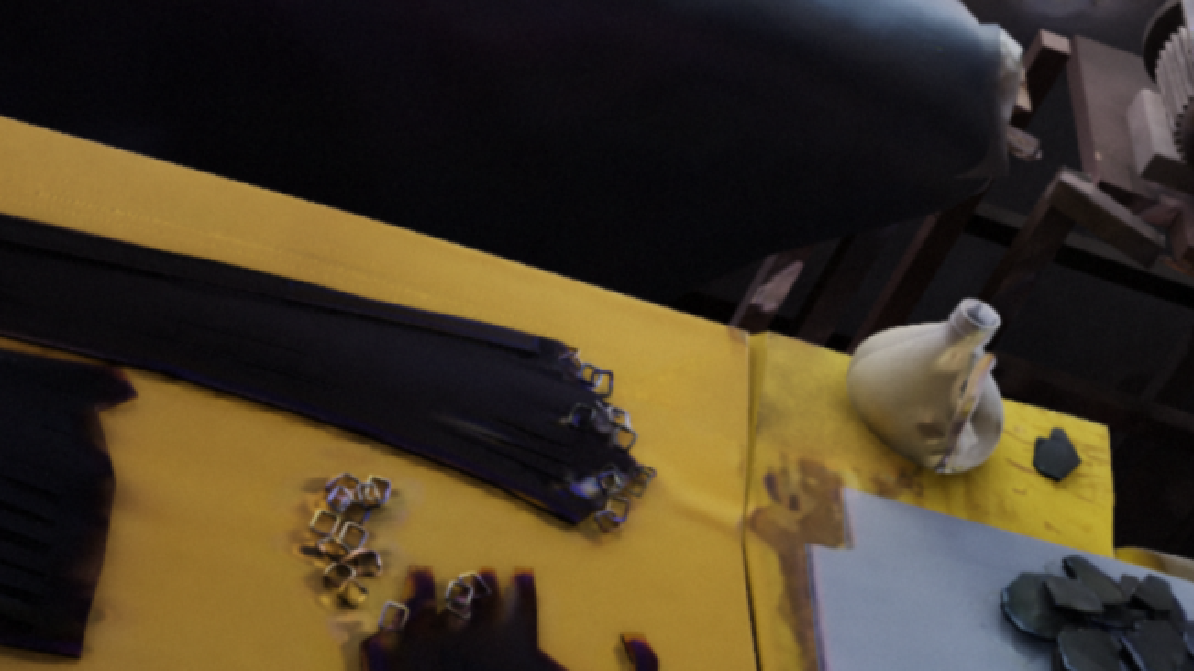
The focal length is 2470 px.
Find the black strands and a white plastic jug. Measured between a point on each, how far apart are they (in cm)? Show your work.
Black strands: at (475, 398), depth ≈ 222.8 cm
White plastic jug: at (923, 418), depth ≈ 234.3 cm
Gap across the image ≈ 43.1 cm
Depth gap = 234.3 - 222.8 = 11.5 cm
Distance = sqrt(gap across the image^2 + depth gap^2) = sqrt(43.1^2 + 11.5^2) = 44.6 cm
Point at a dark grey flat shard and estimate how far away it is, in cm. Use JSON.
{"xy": [1156, 666], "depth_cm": 224.0}
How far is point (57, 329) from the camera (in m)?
2.15
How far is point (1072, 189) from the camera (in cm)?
287.5
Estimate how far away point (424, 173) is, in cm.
295.1
